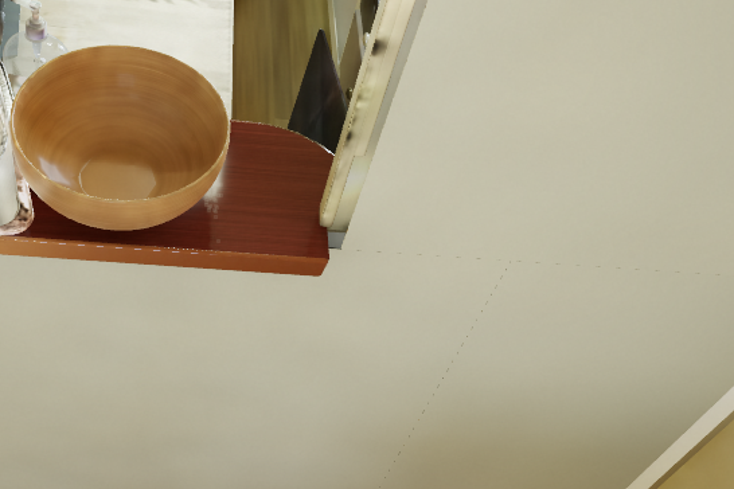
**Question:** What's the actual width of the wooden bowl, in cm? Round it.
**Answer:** roughly 28 cm

